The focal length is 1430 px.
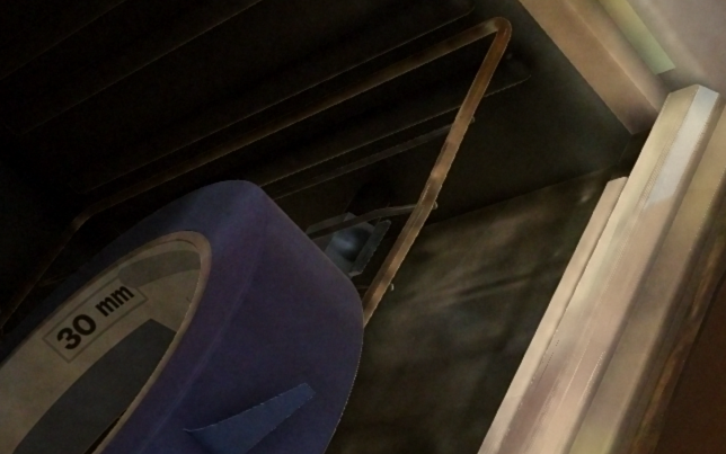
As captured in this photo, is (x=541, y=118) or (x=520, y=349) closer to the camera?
(x=520, y=349)

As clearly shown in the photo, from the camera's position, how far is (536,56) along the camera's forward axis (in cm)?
30.3

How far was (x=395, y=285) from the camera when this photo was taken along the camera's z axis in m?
0.352

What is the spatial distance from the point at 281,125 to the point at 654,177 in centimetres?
10.4

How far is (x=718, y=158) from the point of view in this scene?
282mm

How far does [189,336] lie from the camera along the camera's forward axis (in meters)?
0.217

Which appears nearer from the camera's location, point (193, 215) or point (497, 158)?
point (193, 215)

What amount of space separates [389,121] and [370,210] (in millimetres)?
30

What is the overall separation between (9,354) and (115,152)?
12.7 cm

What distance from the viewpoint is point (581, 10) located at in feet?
0.943

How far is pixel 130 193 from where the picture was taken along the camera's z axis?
40.1 cm

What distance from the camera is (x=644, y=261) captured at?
0.875 feet

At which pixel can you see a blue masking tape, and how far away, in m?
(210, 423), 0.203 m

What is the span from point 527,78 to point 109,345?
0.343ft

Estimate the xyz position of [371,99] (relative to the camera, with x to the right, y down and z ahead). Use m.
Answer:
(0.002, -0.030, 0.338)

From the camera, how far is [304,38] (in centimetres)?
33.2

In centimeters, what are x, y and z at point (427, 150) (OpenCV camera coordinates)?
(1.6, -1.8, 34.2)

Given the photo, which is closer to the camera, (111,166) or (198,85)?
(198,85)
